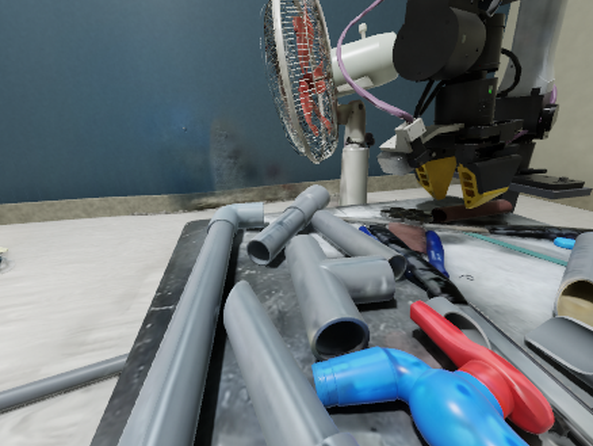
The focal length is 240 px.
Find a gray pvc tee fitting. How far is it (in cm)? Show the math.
Location: (363, 284)
Edge pixels: (297, 301), (393, 275)
Apparent size = √((393 − 297)² + (301 − 275)²) = 99 px
Actual size ≈ 7.0 cm
Depth = focal length × actual size ÷ apparent size = 240 × 7.0 ÷ 99 = 17.0 cm
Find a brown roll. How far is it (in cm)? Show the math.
Location: (496, 206)
Edge pixels: (433, 215), (511, 205)
Apparent size = √((511 − 433)² + (215 − 205)²) = 79 px
Actual size ≈ 11.1 cm
Depth = focal length × actual size ÷ apparent size = 240 × 11.1 ÷ 79 = 33.7 cm
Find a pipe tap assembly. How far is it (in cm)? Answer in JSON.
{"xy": [494, 389], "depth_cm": 9.6}
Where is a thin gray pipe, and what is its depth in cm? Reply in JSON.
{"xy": [12, 399], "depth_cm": 36.6}
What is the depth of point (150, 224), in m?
1.08
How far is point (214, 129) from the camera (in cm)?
113.4
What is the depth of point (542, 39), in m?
0.36
